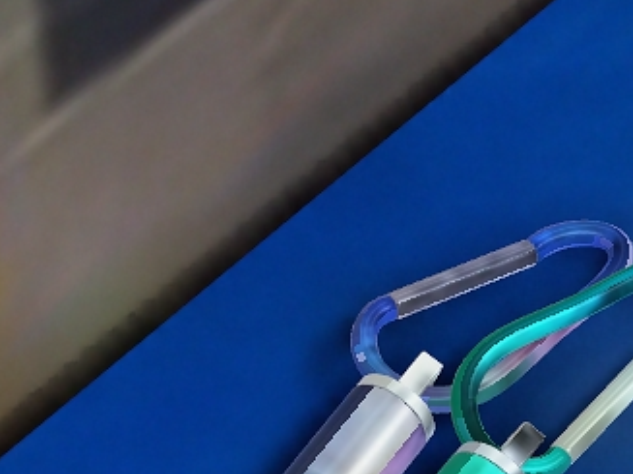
The distance from the camera to the blue carabiner seen at (527, 252) is 55 cm.
The green carabiner seen at (568, 308) appears at a camera distance of 54 cm.
In this image, the depth of the spot at (2, 209) is roughly 53 cm.
The segment joining the green carabiner seen at (568, 308) and the spot at (386, 209) has a length of 4 cm.
The z-distance from the camera to the spot at (446, 159) is 57 cm.
Measured from the camera, the spot at (242, 128) is 56 cm away.
As far as I can tell, the spot at (397, 302) is 54 cm from the camera.
